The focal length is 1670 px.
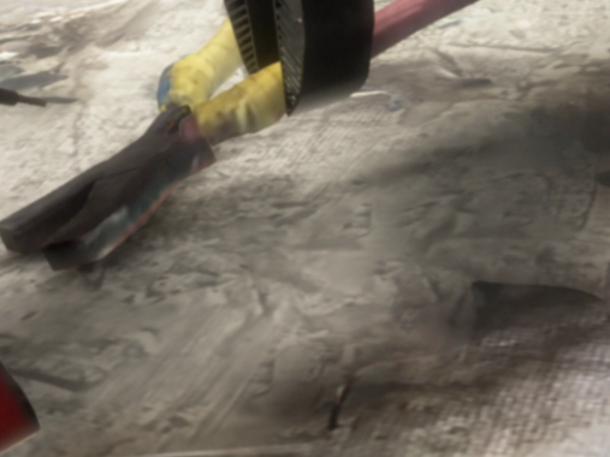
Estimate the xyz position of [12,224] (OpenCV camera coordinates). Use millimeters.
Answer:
(-103, -1, 587)

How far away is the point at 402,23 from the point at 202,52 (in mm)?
82

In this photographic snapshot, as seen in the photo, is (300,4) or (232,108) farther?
(232,108)

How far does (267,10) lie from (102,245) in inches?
4.23

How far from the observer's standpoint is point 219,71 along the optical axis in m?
0.635

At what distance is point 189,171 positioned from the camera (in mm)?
589

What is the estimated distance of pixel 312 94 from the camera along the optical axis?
1.898 feet

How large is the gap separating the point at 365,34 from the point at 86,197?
0.378ft

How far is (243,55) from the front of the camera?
0.614 meters

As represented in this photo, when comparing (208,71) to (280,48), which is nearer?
(280,48)

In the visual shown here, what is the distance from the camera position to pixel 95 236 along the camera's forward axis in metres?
0.561

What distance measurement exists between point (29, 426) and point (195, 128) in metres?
0.190

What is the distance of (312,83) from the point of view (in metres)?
0.574

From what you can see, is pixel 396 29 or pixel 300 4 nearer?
pixel 300 4

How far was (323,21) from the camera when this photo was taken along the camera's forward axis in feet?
1.828

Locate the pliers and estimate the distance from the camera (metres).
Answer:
(66, 239), 0.562 metres

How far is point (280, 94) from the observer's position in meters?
0.589

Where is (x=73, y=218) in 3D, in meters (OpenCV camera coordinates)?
(-0.080, -0.004, 0.574)
